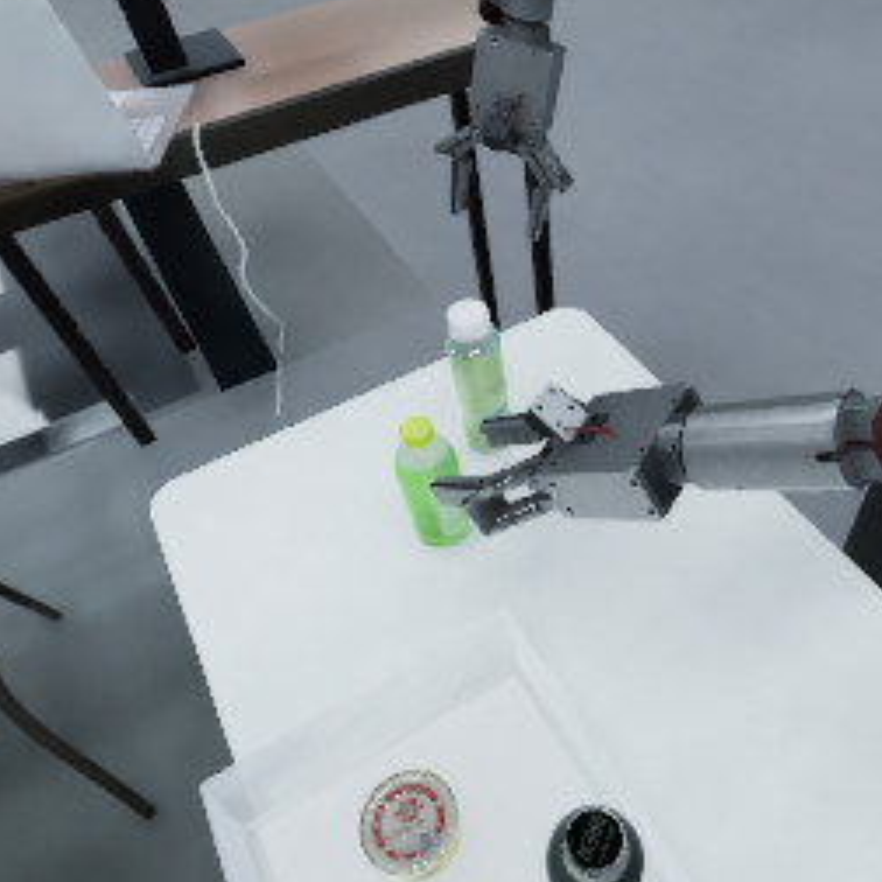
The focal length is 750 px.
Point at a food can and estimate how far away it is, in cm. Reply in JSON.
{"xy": [428, 810], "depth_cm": 57.8}
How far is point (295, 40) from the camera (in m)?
1.268
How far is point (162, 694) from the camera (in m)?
1.534
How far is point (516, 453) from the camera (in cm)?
84.5
